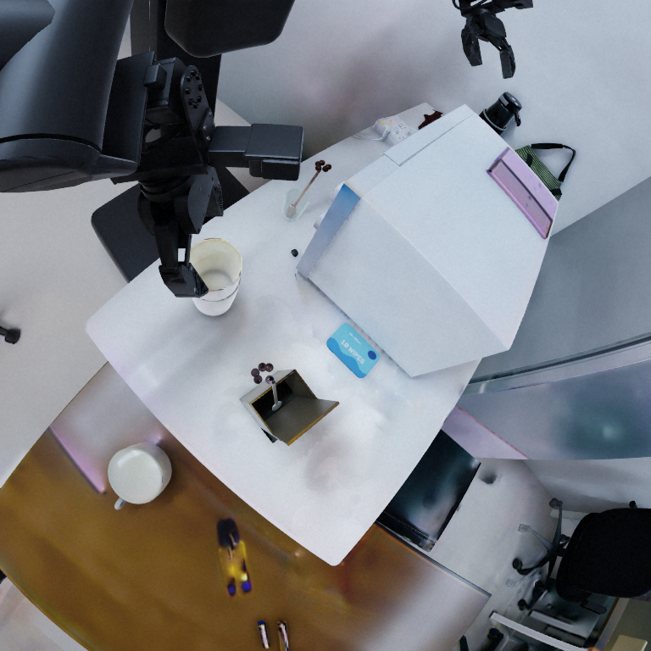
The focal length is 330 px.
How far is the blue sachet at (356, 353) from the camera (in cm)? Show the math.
Actual size ~ 9.4 cm
Opposite edges: (334, 332), (371, 368)
Size in pixels = sqrt((371 - 334)**2 + (368 - 332)**2) = 52 px
Depth = focal length * actual size / size in pixels = 330 * 9.4 / 52 = 59.7 cm
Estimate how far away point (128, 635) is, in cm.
33.2
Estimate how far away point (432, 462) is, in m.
0.89
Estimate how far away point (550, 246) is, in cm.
83.8
